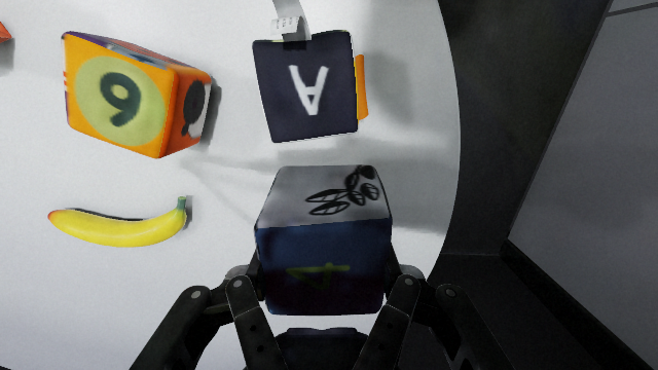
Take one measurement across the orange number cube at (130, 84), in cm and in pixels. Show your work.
Actual size ≈ 8.8 cm
Edges: (111, 143), (143, 47)
Size in the image = √((143 − 111)² + (143 − 47)²) = 101 px
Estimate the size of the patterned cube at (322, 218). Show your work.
Actual size ≈ 10.2 cm
Edges: (322, 165), (322, 315)
Size in the image = 315 − 165 = 150 px
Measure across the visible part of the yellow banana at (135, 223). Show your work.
Actual size ≈ 15.3 cm
Edges: (62, 232), (185, 218)
Size in the image = √((185 − 62)² + (232 − 218)²) = 124 px
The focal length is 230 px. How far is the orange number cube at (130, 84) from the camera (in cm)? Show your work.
Depth = focal length × actual size / size in the image = 230 × 8.8 / 101 = 20.0 cm
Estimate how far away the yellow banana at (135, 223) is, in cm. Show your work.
Depth = focal length × actual size / size in the image = 230 × 15.3 / 124 = 28.4 cm
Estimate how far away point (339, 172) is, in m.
0.172
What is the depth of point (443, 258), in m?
1.251
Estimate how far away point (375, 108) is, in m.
0.263
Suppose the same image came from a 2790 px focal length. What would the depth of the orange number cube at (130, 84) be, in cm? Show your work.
Depth = focal length × actual size / size in the image = 2790 × 8.8 / 101 = 243.1 cm
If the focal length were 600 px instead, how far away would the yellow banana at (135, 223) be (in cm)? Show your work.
Depth = focal length × actual size / size in the image = 600 × 15.3 / 124 = 74.0 cm
